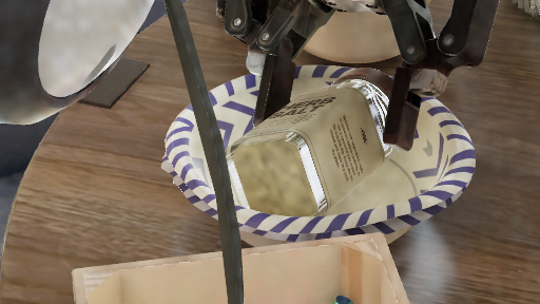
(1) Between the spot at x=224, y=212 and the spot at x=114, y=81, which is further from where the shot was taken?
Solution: spot at x=114, y=81
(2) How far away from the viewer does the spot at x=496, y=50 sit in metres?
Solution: 0.972
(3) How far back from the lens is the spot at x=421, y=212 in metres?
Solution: 0.777
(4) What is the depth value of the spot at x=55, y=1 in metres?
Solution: 0.441
